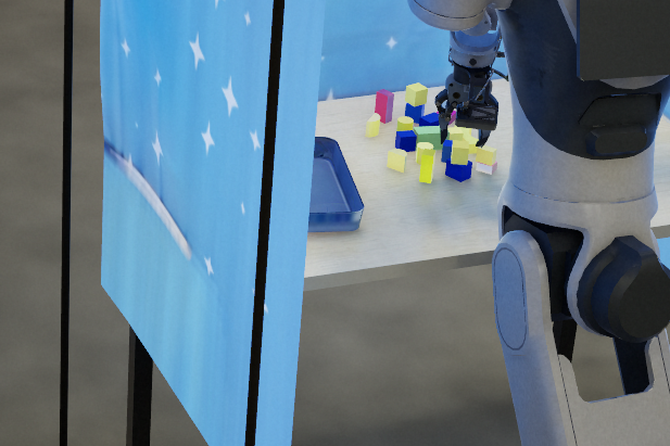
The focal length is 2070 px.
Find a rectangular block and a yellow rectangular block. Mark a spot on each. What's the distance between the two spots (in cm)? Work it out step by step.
Rectangular block: at (383, 101), depth ≈ 369.4 cm
Yellow rectangular block: at (428, 171), depth ≈ 351.6 cm
Difference across the image ≈ 15.3 cm
Depth difference = 369.4 - 351.6 = 17.8 cm
Total distance = √(difference across the image² + depth difference²) = √(15.3² + 17.8²) = 23.5 cm
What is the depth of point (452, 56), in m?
3.43
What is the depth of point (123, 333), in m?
4.39
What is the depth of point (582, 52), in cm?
285.9
